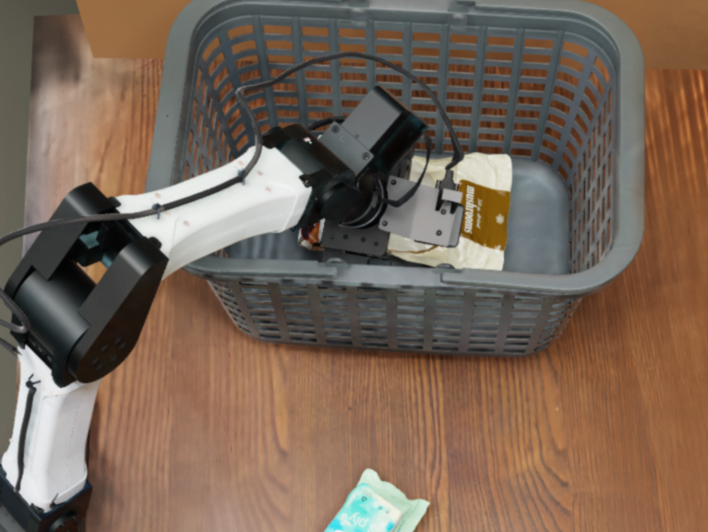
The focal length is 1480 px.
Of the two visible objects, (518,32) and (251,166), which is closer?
(251,166)

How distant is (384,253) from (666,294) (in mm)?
338

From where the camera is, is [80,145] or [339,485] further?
[80,145]

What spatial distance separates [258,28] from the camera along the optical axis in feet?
4.729

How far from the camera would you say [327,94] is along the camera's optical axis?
1527 millimetres

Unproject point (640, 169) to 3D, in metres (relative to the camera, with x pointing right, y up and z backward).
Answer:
(0.255, 0.086, -1.315)

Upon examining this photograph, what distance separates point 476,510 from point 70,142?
2.017 ft

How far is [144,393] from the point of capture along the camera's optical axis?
1536mm

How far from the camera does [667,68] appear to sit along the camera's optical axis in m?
1.690

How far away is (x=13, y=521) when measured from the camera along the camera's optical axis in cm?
136.5

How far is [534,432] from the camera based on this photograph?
150.5 centimetres

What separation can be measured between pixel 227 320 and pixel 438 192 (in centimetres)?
29.5

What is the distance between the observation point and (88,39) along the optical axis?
1683 millimetres

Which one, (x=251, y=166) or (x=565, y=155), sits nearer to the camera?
(x=251, y=166)

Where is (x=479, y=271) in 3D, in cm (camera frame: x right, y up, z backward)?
(10.8, -0.4, -127.6)

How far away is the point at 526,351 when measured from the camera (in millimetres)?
1487

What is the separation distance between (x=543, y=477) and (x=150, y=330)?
440 mm
